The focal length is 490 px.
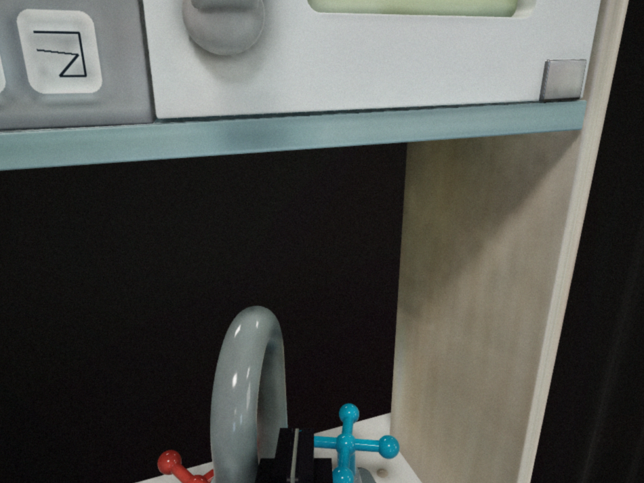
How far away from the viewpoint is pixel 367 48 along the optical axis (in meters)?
0.14

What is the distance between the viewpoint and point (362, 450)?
0.921ft

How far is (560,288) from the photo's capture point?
0.20 m

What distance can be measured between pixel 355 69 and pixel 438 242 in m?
0.15

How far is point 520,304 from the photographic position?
21.9 centimetres

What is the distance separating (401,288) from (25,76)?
0.25m

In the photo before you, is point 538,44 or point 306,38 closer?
point 306,38

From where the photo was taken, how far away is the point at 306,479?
0.16m

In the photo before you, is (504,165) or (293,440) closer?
(293,440)

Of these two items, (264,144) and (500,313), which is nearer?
(264,144)

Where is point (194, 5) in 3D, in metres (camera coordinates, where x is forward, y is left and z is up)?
(0.114, 0.029, 0.055)

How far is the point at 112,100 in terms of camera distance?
121 millimetres

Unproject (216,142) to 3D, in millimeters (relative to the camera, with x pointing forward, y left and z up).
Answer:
(132, 28, 27)

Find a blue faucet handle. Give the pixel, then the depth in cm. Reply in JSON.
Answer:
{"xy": [388, 446], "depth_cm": 27.6}

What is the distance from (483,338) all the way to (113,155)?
195 millimetres

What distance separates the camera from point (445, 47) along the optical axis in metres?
0.15

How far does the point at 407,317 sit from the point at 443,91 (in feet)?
0.63

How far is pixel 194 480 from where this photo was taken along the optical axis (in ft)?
0.83
